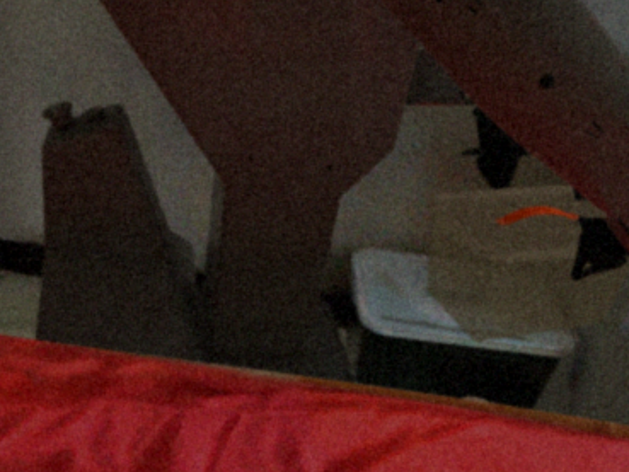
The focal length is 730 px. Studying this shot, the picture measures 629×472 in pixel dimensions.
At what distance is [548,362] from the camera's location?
1453 mm

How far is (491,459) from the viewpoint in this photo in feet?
2.431

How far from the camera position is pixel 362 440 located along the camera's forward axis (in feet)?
2.415

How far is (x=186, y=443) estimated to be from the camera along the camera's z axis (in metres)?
0.695

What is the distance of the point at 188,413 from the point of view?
73.4cm

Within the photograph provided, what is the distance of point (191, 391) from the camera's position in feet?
2.513

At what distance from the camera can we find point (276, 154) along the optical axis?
957 millimetres

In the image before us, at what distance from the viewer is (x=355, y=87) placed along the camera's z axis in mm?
933

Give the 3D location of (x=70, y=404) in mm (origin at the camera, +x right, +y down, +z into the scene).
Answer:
(-238, 169, 718)

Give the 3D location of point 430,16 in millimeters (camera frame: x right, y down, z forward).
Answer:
(97, -176, 614)

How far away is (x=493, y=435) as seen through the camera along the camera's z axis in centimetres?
77.3
